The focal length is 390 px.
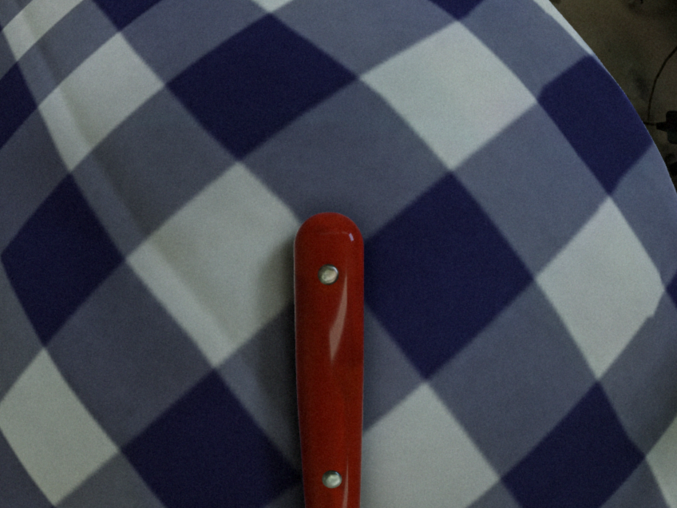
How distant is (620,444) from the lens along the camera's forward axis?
0.308 ft

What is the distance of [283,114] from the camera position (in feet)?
0.364

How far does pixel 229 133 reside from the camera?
4.33 inches

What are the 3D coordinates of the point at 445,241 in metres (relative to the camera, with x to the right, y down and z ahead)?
(0.029, -0.004, 0.104)

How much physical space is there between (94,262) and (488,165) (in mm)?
122

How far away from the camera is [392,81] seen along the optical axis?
0.369 feet

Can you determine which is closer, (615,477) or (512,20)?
(615,477)

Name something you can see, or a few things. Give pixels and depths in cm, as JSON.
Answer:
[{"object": "spoon", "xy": [322, 395], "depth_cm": 8.7}]

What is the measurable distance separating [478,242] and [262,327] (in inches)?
2.51

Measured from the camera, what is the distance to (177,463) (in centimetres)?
9.5

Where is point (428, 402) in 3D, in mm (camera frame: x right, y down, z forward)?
(24, 40, 98)

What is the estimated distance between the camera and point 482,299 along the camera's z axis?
0.102 metres

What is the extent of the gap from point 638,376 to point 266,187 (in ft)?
0.433

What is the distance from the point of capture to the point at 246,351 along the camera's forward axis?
0.329 ft

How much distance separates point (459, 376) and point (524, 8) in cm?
13.5

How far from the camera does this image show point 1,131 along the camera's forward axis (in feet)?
0.374
